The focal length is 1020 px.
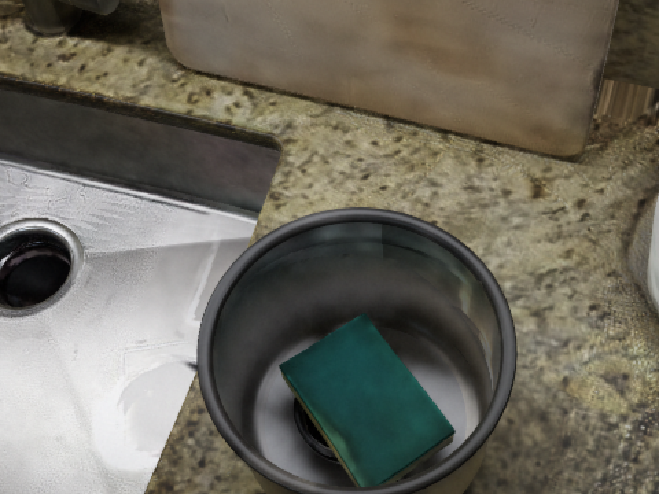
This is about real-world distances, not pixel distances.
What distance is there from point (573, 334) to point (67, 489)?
1.501 ft

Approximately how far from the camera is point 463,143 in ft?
2.833

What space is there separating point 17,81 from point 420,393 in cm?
48.9

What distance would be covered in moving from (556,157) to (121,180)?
447 millimetres

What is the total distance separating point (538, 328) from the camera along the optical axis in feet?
2.535

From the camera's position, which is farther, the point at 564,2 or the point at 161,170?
the point at 161,170

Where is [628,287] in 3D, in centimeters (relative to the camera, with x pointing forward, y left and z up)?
(78.4, -23.3, -3.2)

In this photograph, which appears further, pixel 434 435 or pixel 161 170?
pixel 161 170

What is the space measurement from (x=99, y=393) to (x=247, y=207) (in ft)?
0.747

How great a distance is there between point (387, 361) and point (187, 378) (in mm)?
286

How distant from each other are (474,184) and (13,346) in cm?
46.5

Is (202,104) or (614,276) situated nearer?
(614,276)

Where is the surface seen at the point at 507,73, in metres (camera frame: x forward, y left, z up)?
(0.794, -0.140, 0.136)

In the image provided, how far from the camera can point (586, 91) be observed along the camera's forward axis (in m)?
0.780

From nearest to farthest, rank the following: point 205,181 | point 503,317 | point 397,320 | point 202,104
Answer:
1. point 503,317
2. point 397,320
3. point 202,104
4. point 205,181

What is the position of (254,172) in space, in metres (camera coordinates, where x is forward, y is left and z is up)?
(0.949, 0.070, 0.070)

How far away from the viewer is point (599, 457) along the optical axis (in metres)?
0.719

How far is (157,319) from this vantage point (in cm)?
97.4

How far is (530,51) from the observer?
30.35 inches

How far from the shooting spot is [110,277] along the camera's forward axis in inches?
39.44

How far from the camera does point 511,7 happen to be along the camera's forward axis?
29.46 inches

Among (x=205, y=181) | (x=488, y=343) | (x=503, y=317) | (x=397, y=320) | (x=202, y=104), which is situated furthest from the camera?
(x=205, y=181)

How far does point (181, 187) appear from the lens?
101.7cm
